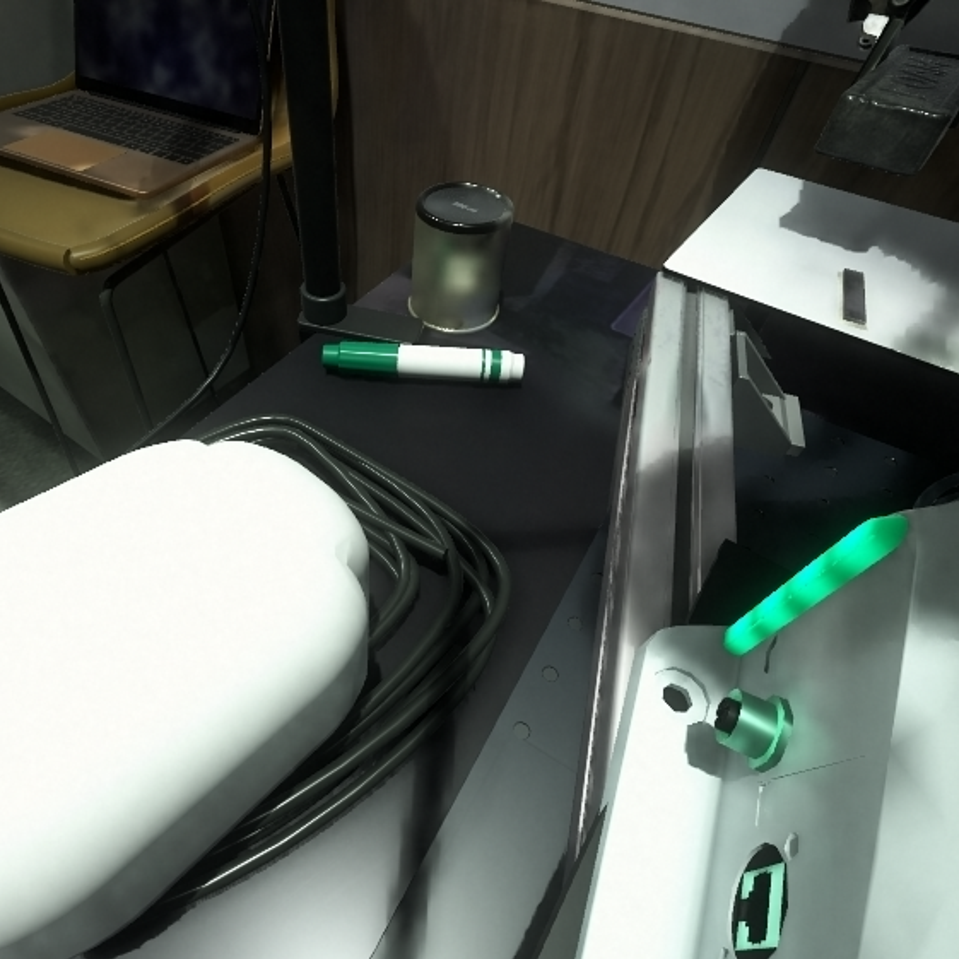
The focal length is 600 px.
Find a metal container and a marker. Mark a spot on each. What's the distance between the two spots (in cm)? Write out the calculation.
Metal container: at (470, 281), depth ≈ 35.3 cm
Marker: at (482, 359), depth ≈ 33.6 cm
Difference across the image ≈ 5.0 cm
Depth difference = 35.3 - 33.6 = 1.7 cm
Total distance = √(difference across the image² + depth difference²) = √(5.0² + 1.7²) = 5.3 cm
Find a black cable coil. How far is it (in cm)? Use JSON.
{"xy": [294, 799], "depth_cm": 19.4}
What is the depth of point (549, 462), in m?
0.313
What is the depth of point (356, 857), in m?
0.197
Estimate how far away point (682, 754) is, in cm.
16.3
